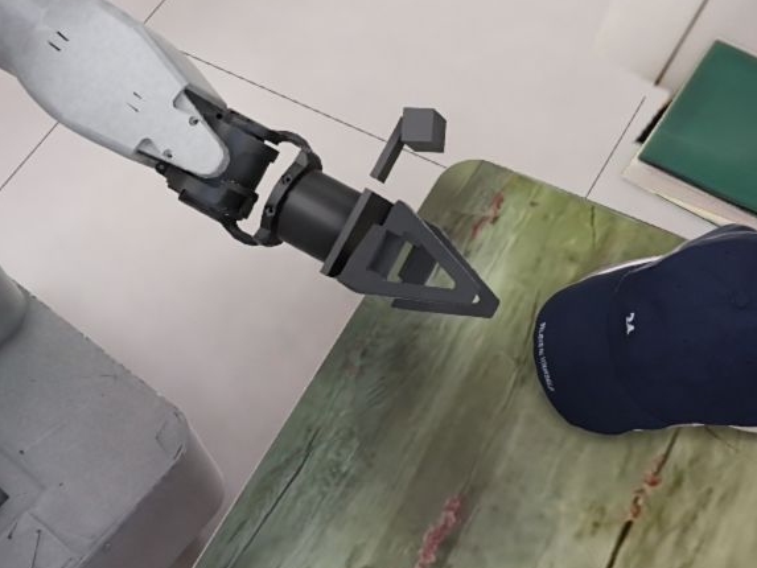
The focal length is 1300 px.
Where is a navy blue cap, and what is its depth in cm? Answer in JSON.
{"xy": [724, 338], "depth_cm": 113.5}
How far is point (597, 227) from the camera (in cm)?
136.9
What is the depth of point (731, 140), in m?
2.009
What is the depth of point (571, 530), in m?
1.200
